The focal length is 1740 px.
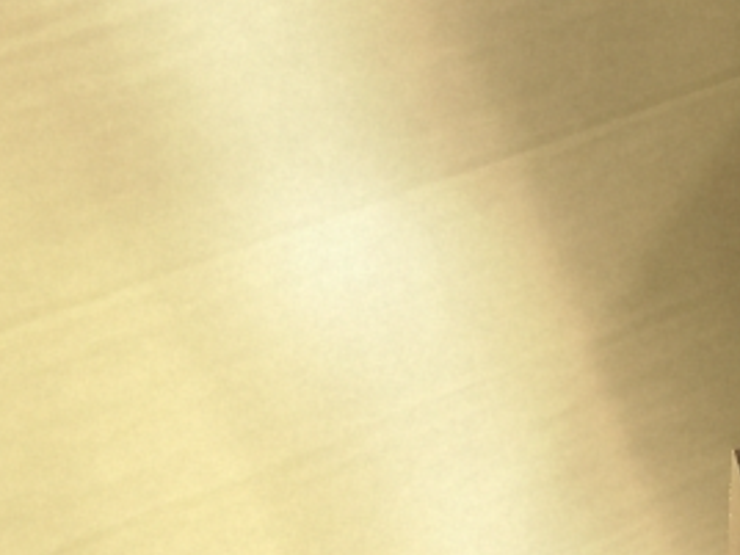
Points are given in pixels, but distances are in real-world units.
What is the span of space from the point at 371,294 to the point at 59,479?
0.141 feet

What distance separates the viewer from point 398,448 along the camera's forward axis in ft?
0.717

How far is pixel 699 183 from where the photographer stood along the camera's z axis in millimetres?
228

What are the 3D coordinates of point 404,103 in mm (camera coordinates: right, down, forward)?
(4, -21, 209)

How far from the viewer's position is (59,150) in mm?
193

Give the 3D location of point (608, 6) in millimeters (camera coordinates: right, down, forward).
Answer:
(30, -34, 217)

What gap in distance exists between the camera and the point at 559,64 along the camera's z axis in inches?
8.50

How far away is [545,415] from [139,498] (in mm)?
54

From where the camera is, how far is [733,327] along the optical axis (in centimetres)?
23.5

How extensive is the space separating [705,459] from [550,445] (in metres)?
0.025

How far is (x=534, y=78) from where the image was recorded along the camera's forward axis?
0.215m

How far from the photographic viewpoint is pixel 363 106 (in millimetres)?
206

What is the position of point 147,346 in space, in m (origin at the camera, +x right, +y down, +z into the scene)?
(-0.026, 0.008, 0.202)

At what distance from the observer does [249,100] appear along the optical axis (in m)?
0.201

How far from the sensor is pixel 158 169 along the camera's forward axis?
198mm
